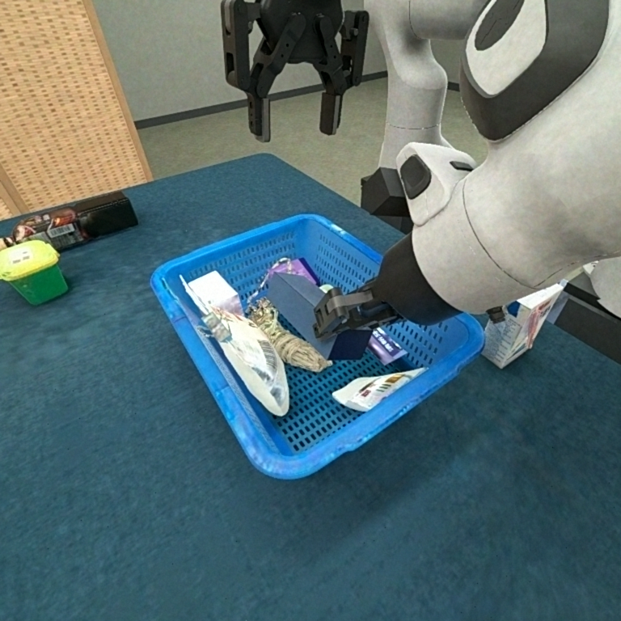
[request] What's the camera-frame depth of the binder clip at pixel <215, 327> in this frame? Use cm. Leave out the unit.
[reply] 33.8
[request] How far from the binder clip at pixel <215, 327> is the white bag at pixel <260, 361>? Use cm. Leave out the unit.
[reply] 6.4
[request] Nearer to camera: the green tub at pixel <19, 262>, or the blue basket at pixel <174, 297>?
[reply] blue basket
